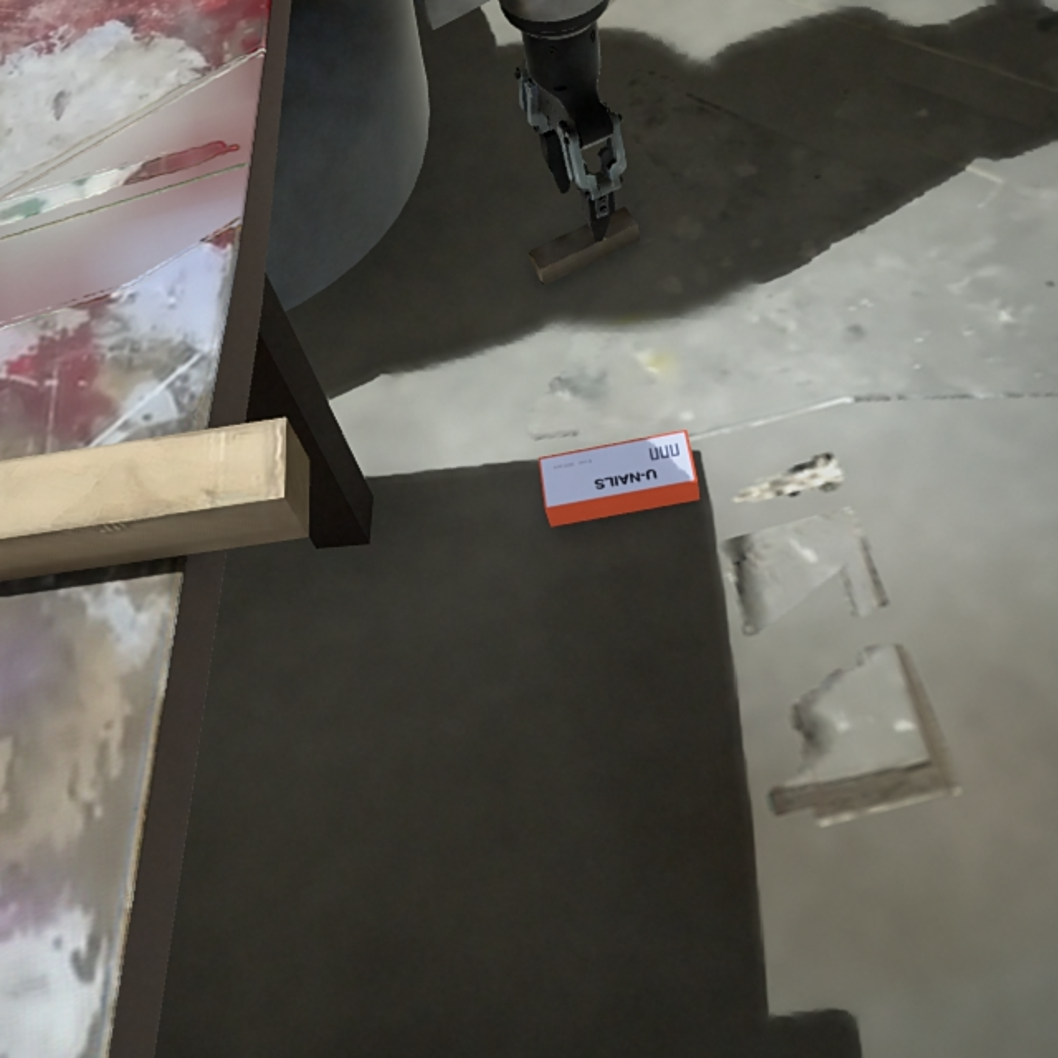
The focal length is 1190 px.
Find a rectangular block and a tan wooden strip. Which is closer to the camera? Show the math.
Rectangular block: at (584, 247), depth ≈ 92.0 cm
Tan wooden strip: at (88, 519), depth ≈ 29.4 cm
Compare the depths: 29.4 < 92.0
Answer: tan wooden strip
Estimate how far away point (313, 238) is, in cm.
83.1
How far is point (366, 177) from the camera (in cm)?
83.8
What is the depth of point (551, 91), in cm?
77.7
